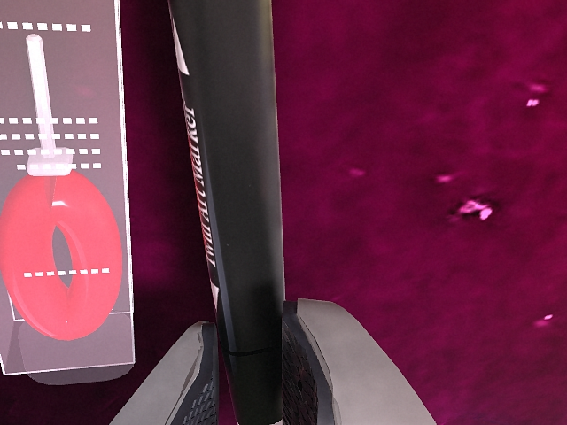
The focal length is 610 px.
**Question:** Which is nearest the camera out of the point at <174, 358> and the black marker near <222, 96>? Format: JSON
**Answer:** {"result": "black marker near <222, 96>"}

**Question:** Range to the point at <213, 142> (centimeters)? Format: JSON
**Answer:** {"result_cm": 9.5}

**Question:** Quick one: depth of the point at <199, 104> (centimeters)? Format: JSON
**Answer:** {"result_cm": 9.2}

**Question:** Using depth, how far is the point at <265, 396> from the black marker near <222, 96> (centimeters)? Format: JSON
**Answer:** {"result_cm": 7.6}

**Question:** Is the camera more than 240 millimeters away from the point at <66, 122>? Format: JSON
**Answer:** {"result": false}

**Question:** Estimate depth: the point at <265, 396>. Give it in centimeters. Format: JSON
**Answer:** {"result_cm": 13.8}

